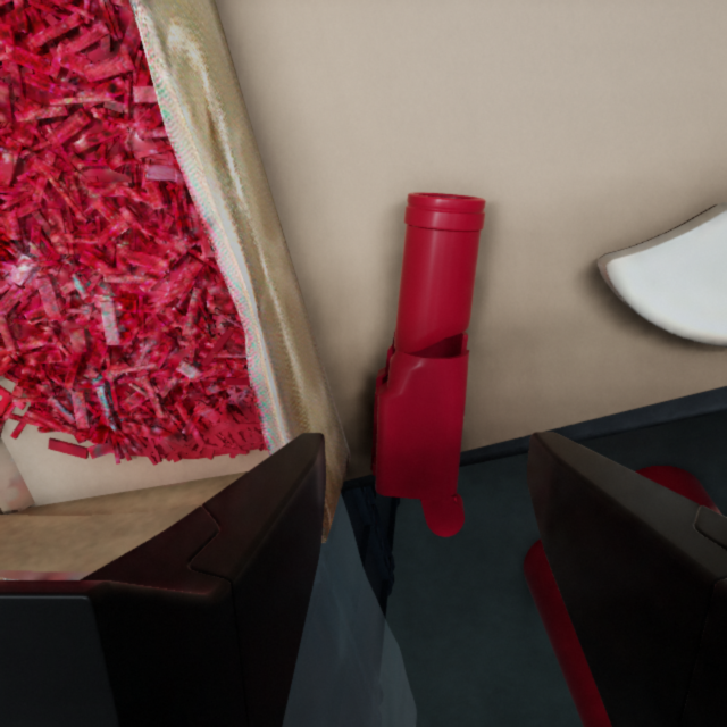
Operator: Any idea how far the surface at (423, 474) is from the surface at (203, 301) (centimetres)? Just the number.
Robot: 10.5
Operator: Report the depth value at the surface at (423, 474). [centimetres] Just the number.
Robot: 21.7
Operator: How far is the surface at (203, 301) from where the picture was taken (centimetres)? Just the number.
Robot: 22.4
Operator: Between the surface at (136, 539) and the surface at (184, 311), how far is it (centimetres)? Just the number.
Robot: 8.8
